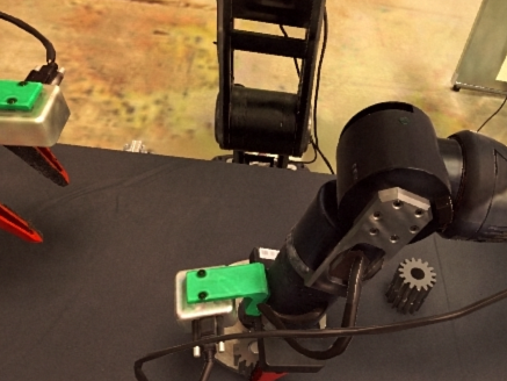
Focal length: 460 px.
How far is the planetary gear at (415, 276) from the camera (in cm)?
48.2
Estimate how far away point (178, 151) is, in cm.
189.1
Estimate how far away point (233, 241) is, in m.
0.546
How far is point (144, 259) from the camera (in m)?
0.513
